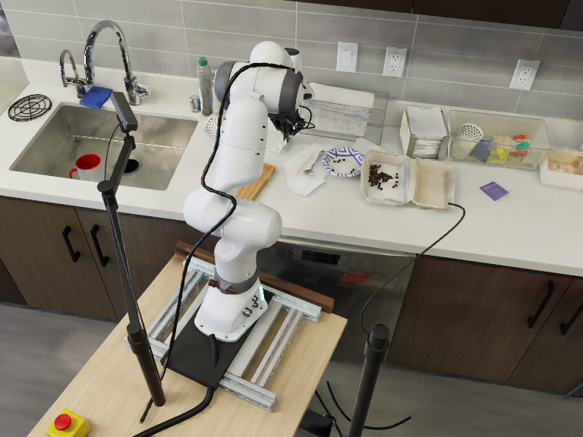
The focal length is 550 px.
- depth of the clamshell box @ (429, 176): 1.92 meters.
- camera range to the clear organizer bin @ (486, 152): 1.92 meters.
- the clamshell box @ (429, 176) end-to-end length: 0.32 meters.
